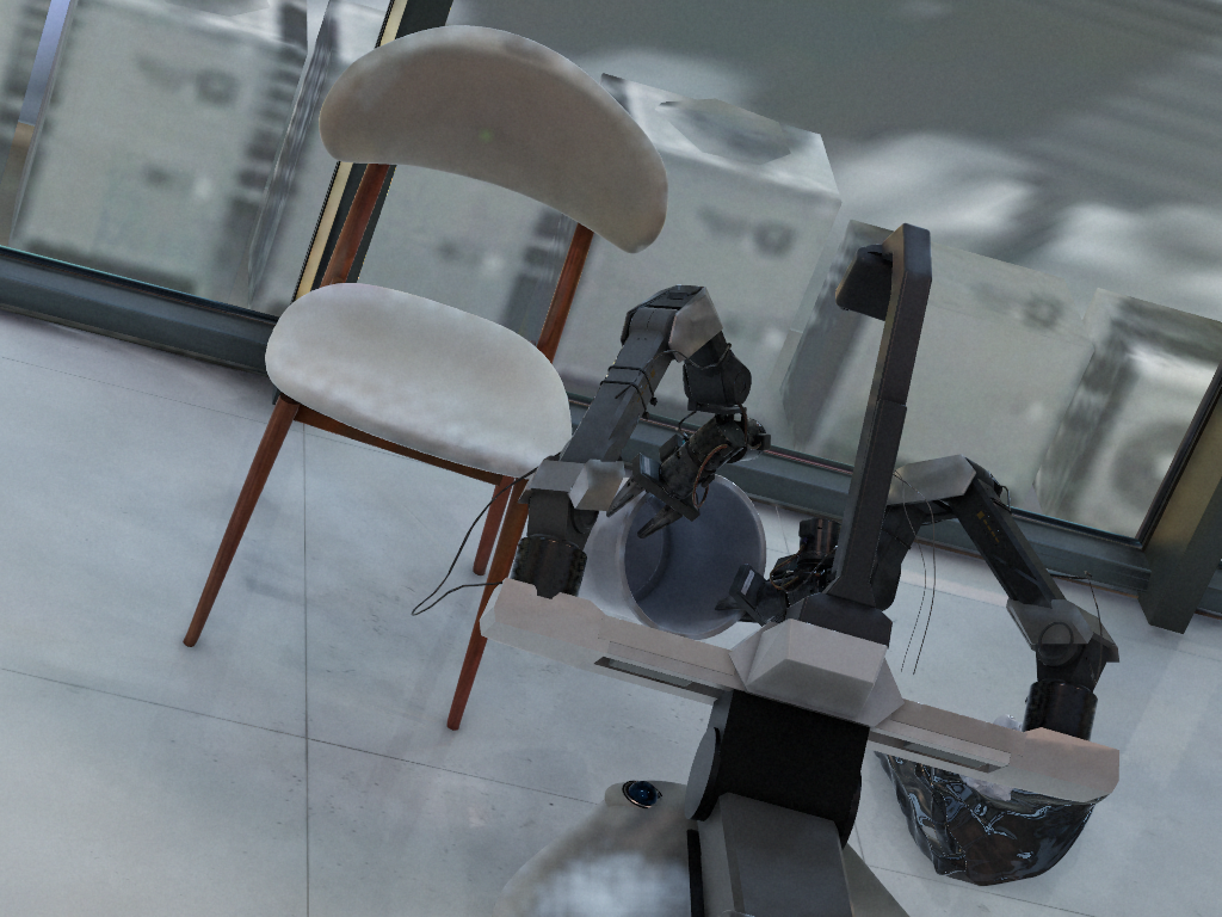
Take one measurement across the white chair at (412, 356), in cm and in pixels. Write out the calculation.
Actual size ≈ 40.2 cm
Endpoints: (278, 321), (566, 396)
Size in pixels = √((566 - 278)² + (396 - 321)²) = 298 px
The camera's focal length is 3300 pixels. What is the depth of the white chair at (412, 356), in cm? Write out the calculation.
Depth = focal length × actual size / size in pixels = 3300 × 40.2 / 298 = 445.2 cm
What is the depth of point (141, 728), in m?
4.25
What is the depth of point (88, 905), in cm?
391.6
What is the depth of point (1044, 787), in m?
4.06
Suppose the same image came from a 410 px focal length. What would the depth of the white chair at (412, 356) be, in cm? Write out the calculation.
Depth = focal length × actual size / size in pixels = 410 × 40.2 / 298 = 55.3 cm
